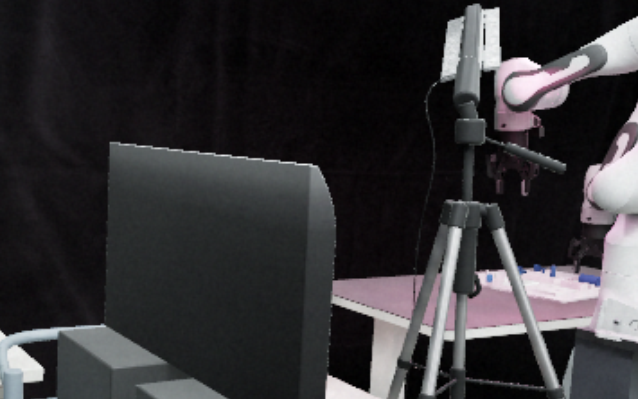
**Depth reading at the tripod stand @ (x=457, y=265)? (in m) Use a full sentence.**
The tripod stand @ (x=457, y=265) is at a depth of 1.66 m.

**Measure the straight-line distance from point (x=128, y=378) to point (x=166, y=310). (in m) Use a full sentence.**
As the crow flies, point (x=128, y=378) to point (x=166, y=310) is 0.11 m.

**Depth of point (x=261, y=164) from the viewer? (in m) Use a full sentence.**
The scene depth at point (x=261, y=164) is 1.03 m.

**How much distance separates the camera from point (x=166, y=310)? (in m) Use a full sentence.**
The distance from the camera to point (x=166, y=310) comes out to 1.24 m.

